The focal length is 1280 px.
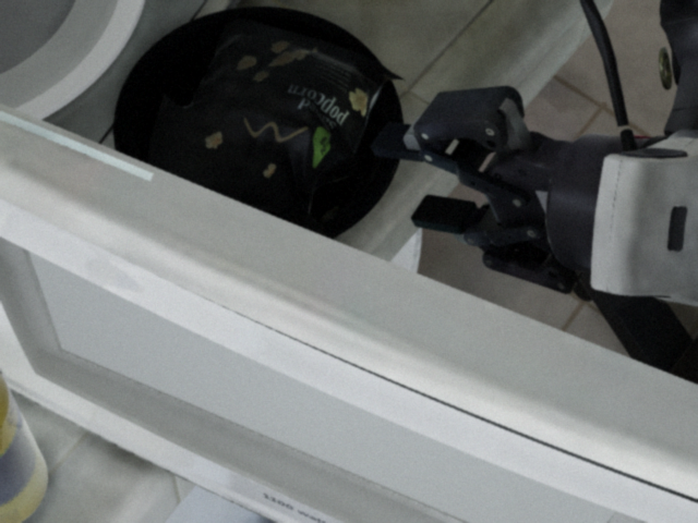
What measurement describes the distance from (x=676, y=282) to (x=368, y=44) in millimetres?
368

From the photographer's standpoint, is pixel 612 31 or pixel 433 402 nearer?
pixel 433 402

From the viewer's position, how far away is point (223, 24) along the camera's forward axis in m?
0.828

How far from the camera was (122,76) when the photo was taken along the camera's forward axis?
80.9cm

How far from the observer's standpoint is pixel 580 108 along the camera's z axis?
2005 millimetres

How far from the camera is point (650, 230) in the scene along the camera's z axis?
0.581 metres

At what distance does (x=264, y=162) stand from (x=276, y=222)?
278 mm

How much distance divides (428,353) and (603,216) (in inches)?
6.19

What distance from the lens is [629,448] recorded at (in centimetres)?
45.2

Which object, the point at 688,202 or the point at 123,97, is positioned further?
the point at 123,97

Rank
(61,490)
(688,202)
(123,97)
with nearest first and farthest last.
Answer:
(688,202)
(61,490)
(123,97)

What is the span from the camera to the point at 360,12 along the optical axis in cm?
91.0

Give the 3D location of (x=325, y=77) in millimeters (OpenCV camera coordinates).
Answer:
(-14, -111, 774)

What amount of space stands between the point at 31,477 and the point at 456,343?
32.3 cm

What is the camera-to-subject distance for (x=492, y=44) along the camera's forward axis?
0.901 metres

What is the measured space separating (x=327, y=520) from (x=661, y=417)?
260 millimetres

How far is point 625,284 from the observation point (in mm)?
581

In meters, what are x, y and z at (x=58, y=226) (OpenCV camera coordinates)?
(-0.110, -0.013, 0.486)

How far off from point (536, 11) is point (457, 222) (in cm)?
23.0

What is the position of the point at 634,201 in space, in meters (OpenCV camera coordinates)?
(0.128, -0.027, 0.575)

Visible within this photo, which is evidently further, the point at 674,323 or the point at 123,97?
the point at 674,323

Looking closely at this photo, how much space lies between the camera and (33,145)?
1.607ft

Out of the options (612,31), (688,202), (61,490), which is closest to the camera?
(688,202)
